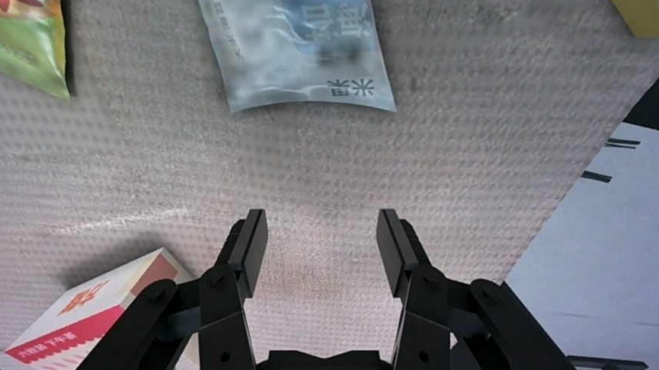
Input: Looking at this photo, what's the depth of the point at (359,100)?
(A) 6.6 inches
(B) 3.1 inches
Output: A
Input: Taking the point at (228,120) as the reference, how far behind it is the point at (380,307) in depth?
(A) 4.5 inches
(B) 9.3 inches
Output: A
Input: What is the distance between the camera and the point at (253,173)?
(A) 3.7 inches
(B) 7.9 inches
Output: B
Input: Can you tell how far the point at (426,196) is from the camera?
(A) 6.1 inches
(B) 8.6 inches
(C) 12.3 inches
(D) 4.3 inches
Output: B
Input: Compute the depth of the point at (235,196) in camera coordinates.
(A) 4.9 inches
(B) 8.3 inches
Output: B
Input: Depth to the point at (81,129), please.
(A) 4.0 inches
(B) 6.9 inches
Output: B
